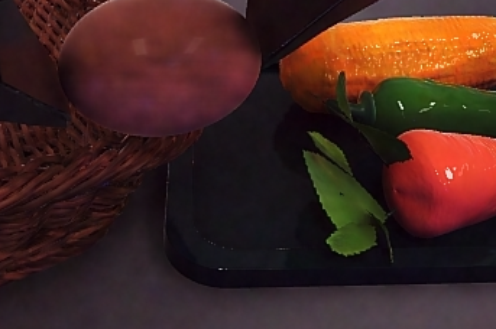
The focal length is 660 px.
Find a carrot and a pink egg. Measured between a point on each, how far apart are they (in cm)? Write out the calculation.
Carrot: at (444, 172), depth ≈ 24.4 cm
Pink egg: at (188, 62), depth ≈ 17.6 cm
Gap in the image plane ≈ 9.4 cm
Depth gap = 24.4 − 17.6 = 6.8 cm
Total distance = √(gap in the image plane² + depth gap²) = √(9.4² + 6.8²) = 11.6 cm
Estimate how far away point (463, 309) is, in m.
0.245
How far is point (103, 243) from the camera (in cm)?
26.1
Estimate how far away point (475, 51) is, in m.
0.329
